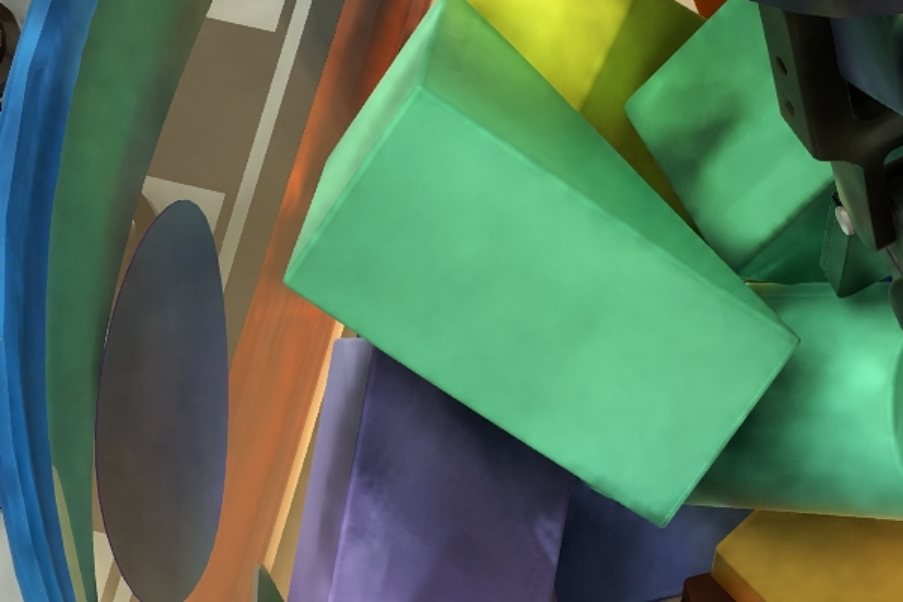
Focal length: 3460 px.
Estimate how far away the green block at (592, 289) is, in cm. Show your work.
True size ≈ 8.0 cm
Edge pixels: (350, 123), (756, 402)
Apparent size = √((756 − 350)² + (402 − 123)²) = 493 px
Distance from the camera = focal length × true size / apparent size = 3460 × 8.0 / 493 = 56.1 cm
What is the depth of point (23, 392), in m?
0.453
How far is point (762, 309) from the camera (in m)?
0.528
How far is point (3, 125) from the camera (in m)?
0.465
